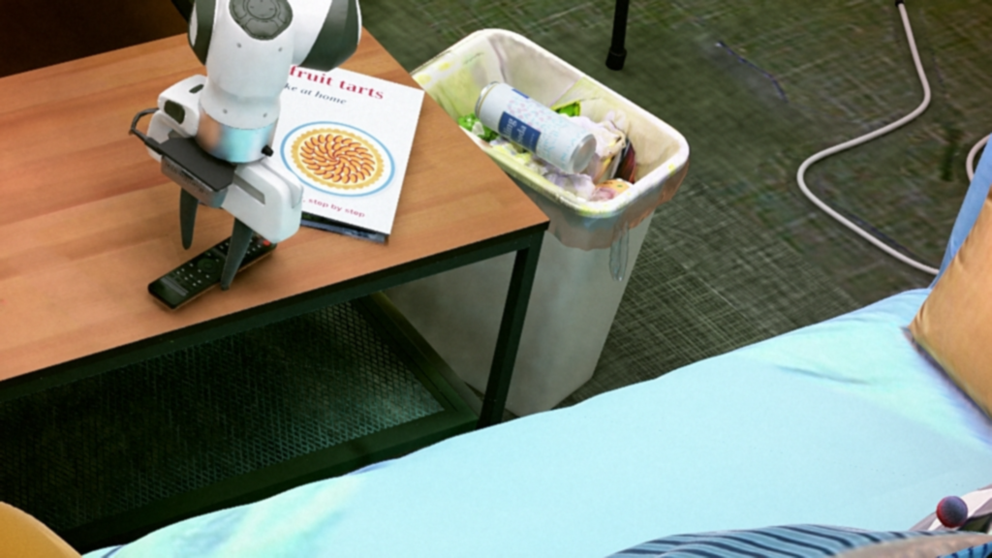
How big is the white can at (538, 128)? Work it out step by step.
True size ~ 15.9 cm
Endpoints: (479, 95), (591, 159)
Size in pixels = sqrt((591 - 479)**2 + (159 - 95)**2) = 129 px
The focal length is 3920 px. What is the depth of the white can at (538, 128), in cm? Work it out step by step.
Distance from the camera = focal length * true size / size in pixels = 3920 * 15.9 / 129 = 483.2 cm
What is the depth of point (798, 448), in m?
4.36
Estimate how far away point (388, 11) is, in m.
5.59
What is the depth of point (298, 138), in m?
4.54
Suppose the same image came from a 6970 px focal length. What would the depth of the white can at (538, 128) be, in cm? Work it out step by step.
Distance from the camera = focal length * true size / size in pixels = 6970 * 15.9 / 129 = 859.1 cm
